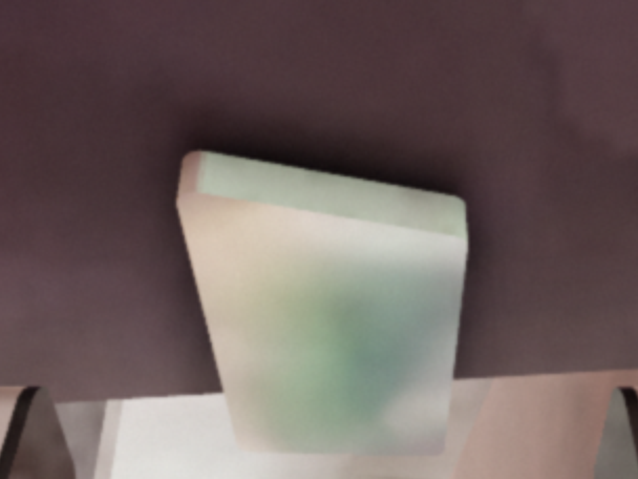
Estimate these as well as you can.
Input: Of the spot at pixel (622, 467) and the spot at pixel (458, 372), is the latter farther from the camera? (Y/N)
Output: Y
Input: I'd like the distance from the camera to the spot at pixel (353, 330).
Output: 0.128 m
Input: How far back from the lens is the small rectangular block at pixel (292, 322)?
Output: 0.127 m
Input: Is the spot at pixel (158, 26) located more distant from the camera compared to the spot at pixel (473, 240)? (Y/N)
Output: N
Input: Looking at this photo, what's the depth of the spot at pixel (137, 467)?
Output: 1.242 m
